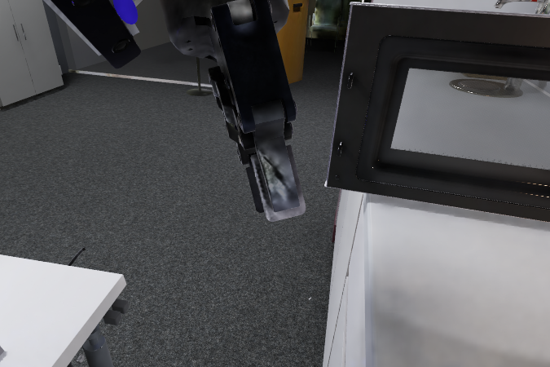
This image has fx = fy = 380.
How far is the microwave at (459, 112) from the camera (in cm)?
47.0
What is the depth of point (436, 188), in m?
0.533
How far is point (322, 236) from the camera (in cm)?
207.6
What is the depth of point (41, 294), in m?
0.590
